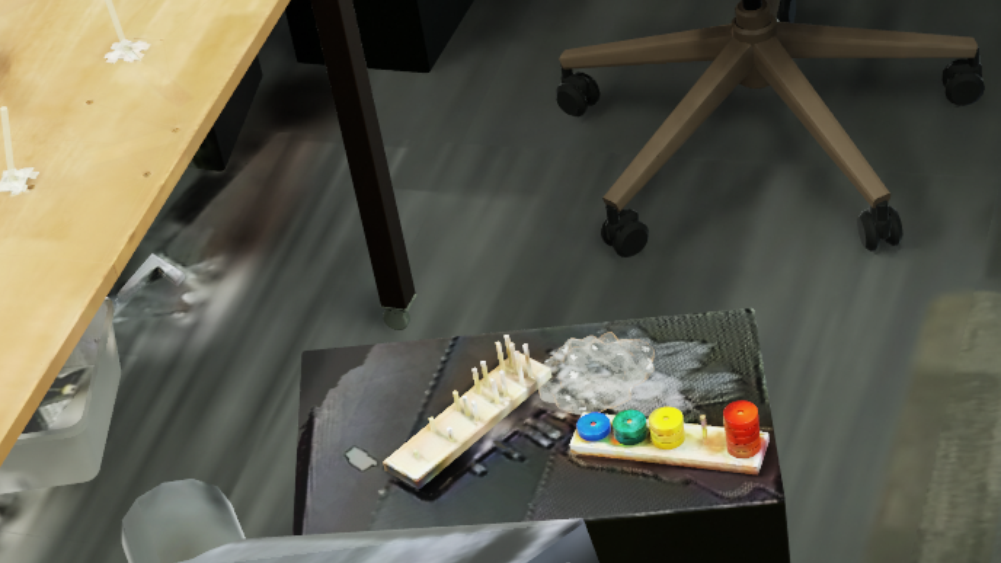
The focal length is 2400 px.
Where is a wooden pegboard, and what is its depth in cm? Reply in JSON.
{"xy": [447, 435], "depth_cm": 261.2}
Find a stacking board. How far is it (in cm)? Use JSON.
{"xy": [706, 451], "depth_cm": 253.1}
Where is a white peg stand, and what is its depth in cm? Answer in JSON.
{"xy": [6, 184], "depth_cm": 268.2}
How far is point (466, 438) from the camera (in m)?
2.604
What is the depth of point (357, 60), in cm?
318.4
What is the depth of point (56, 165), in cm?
269.9
